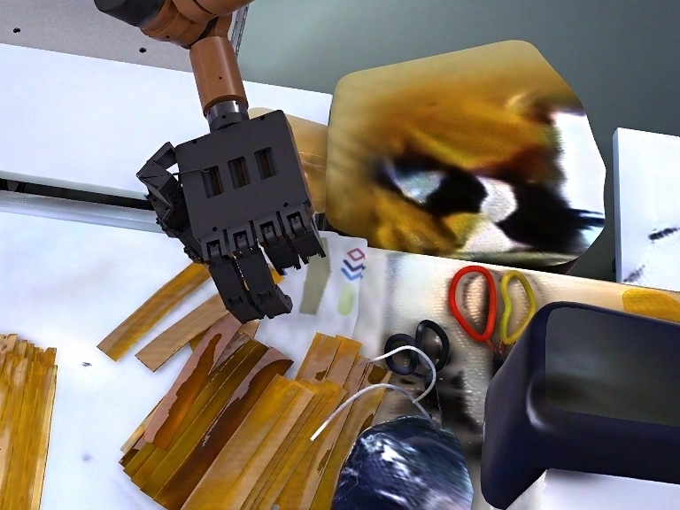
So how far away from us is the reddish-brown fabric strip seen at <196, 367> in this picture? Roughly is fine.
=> Approx. 110 centimeters
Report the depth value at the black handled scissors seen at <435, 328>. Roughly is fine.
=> Approx. 116 centimeters
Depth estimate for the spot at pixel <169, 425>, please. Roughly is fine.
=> Approx. 107 centimeters
